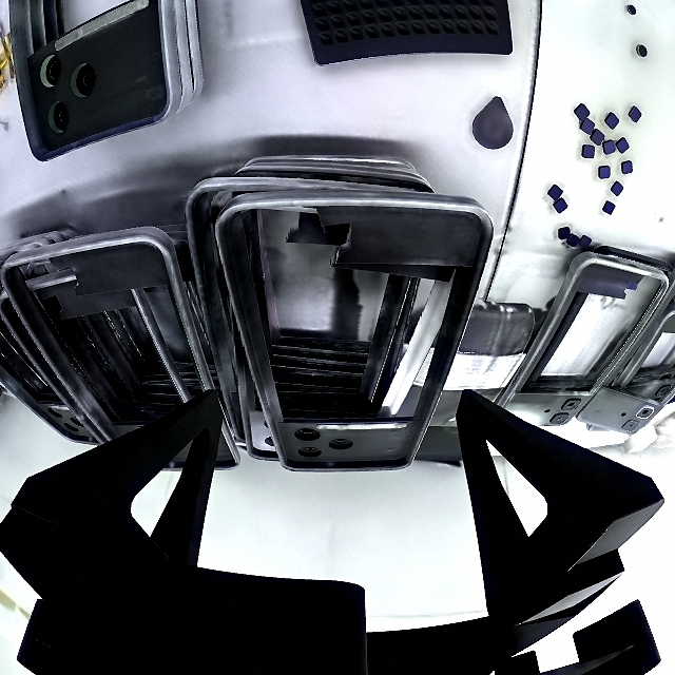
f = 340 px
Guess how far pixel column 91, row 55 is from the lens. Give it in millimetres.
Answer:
70 mm
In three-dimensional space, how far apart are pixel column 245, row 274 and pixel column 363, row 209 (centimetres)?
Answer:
4.5 cm
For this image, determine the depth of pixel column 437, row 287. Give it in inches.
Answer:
4.9 in
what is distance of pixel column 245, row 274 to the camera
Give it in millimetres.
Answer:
108 mm
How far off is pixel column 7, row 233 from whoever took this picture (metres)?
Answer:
0.168 m
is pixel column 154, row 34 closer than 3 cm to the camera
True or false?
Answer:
false
